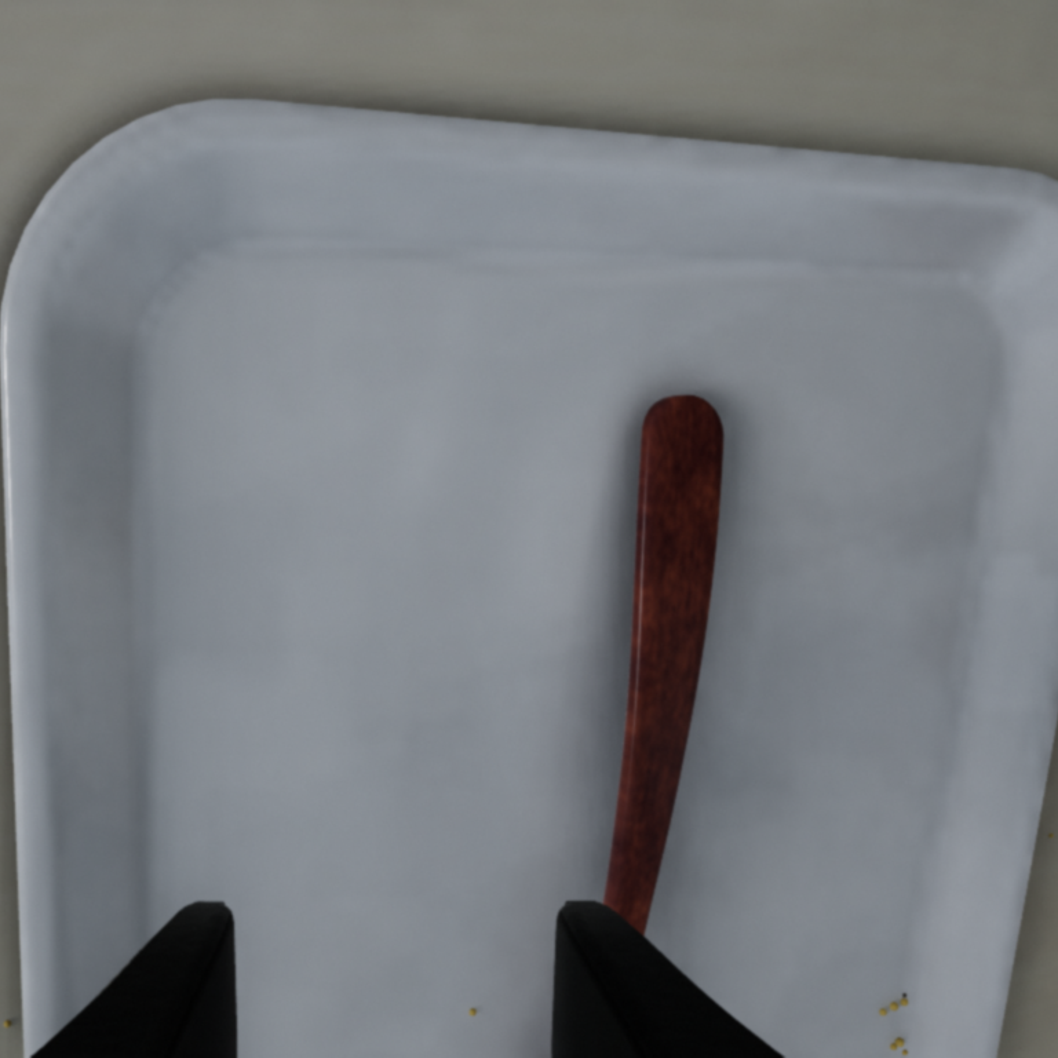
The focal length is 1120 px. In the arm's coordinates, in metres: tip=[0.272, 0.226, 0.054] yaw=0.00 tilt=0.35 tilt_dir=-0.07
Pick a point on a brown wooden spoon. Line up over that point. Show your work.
Brown wooden spoon: pixel (656, 681)
Where the gripper would land: (267, 780)
Gap right in the picture ~ 0.063 m
Gap up in the picture ~ 0.013 m
Picture right, in the arm's axes = (cos(yaw), sin(yaw)) = (cos(0.00), sin(0.00)) = (1.000, 0.000)
Picture up, in the arm's axes = (-sin(yaw), cos(yaw)) = (0.000, 1.000)
Move = gap right * picture right + gap up * picture up = 0.063 * (1.000, 0.000) + 0.013 * (0.000, 1.000) = (0.063, 0.013) m
New position = tip + move = (0.272, 0.226) + (0.063, 0.013) = (0.335, 0.239) m
Distance to move = sqrt(0.063**2 + 0.013**2) = 0.064 m
Lined up before the move (within 0.02 m)? 0.064 >= 0.02, so no
